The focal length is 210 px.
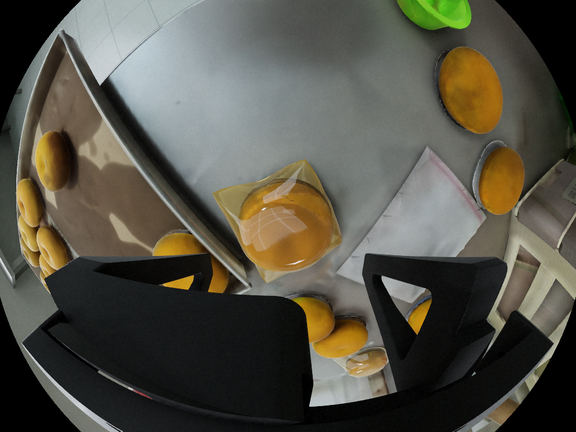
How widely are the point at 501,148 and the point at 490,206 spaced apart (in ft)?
0.225

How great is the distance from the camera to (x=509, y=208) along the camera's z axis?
5.70 inches

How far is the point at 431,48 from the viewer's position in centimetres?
11.2

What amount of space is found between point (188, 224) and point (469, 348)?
190 mm

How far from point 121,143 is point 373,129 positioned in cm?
21.3

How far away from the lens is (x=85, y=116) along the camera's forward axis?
0.130 m

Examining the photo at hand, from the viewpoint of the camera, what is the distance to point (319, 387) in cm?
43.3

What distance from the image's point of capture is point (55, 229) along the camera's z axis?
198 mm

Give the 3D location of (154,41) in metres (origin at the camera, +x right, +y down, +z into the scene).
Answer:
(-0.121, -0.159, 0.110)

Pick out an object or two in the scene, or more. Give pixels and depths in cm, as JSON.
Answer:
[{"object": "packed round pastry", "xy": [289, 236], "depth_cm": 15.5}, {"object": "round golden-orange bun", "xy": [473, 109], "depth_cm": 10.7}, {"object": "yellow donut", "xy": [59, 172], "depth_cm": 12.9}]

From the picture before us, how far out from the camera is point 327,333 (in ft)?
0.733

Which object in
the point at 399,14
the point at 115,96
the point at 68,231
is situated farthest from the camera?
the point at 68,231

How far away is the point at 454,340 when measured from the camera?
0.038m

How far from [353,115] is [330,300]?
213 millimetres

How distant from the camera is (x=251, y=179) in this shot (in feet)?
0.572

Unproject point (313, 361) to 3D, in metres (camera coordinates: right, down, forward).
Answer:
(0.050, 0.285, 0.332)

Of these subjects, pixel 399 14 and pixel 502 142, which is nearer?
pixel 399 14

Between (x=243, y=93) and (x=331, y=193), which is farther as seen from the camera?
(x=331, y=193)
